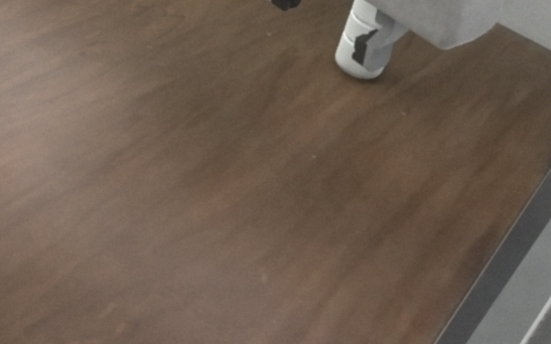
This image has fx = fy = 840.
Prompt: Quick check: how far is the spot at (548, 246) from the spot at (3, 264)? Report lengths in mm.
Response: roughly 1625 mm

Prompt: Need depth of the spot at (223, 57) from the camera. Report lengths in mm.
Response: roughly 811 mm

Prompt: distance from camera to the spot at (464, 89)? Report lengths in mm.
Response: roughly 885 mm

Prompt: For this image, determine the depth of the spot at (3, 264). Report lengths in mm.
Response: roughly 555 mm

